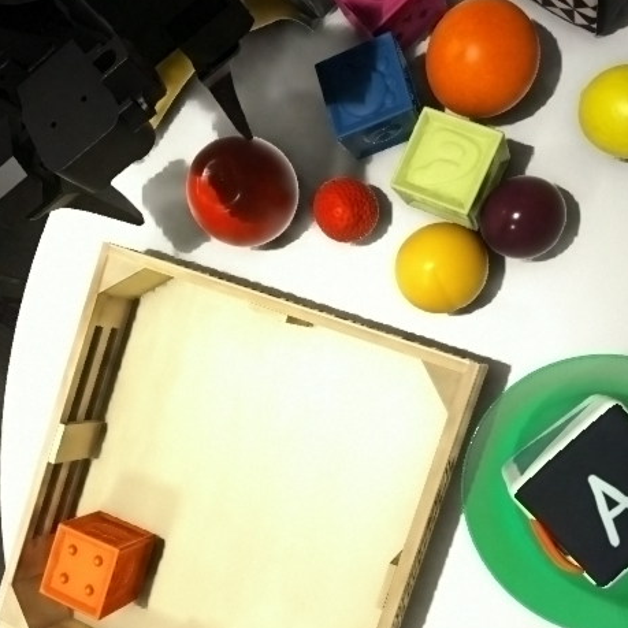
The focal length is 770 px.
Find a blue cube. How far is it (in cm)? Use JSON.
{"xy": [379, 82], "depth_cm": 49.8}
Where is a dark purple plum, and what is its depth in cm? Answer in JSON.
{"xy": [512, 226], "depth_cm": 47.4}
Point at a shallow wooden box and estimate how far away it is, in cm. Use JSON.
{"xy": [264, 531], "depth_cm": 56.6}
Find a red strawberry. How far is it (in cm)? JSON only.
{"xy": [348, 199], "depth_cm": 51.1}
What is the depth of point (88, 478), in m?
0.615
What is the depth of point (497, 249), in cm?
49.4
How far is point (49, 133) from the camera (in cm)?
37.3
